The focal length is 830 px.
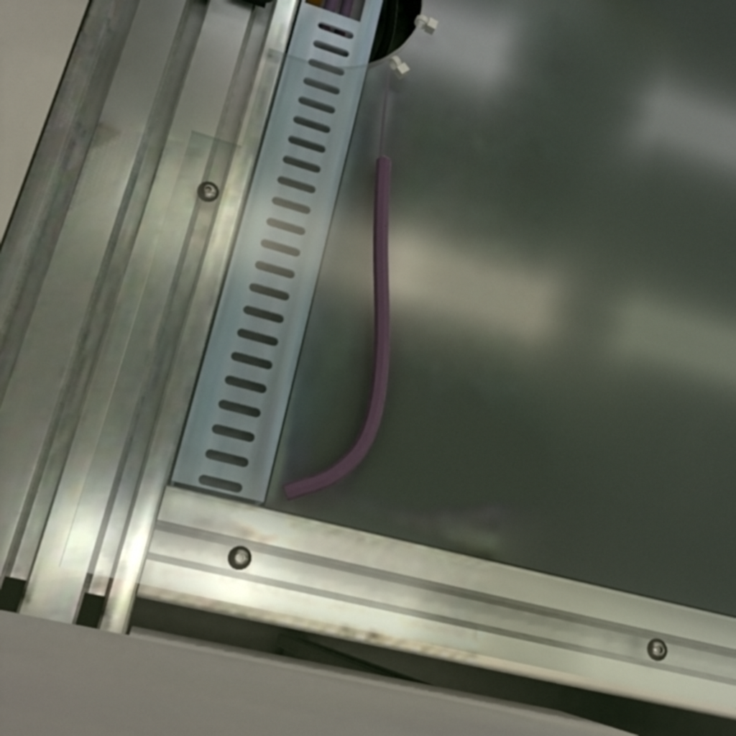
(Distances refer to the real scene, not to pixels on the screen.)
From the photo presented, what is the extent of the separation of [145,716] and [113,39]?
1.111 feet

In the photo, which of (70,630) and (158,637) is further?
(158,637)

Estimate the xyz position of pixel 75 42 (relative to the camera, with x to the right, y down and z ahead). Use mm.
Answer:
(-132, -148, 378)

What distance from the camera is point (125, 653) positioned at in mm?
240

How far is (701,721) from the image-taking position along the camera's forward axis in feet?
3.872

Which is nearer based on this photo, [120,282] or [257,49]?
[120,282]

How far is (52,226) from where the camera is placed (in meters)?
0.360

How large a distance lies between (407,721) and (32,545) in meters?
0.182

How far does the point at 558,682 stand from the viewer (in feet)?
1.183

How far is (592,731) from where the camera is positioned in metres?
0.325

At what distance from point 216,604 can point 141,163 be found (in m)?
0.197

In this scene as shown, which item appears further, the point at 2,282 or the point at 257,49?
the point at 257,49

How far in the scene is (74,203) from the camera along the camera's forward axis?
0.356 metres

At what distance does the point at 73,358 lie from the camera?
0.341 metres

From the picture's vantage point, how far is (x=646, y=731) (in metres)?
1.156

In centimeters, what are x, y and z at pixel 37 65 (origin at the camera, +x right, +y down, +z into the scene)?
(-14.6, -13.3, 36.7)

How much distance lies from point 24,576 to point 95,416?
6.7 centimetres
